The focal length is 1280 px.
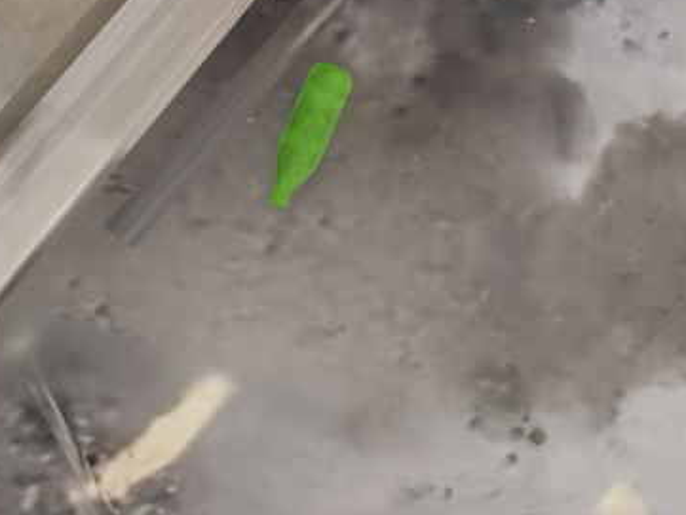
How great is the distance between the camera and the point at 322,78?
1852mm

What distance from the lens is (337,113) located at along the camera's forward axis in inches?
73.31

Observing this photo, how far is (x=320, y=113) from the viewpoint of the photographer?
1.842 metres

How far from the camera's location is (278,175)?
1843 mm

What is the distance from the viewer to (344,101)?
1.875 m

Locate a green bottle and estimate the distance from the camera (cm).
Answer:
[316, 120], 184.0 cm

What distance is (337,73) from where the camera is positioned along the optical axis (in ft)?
6.082

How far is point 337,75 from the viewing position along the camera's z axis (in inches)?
72.98
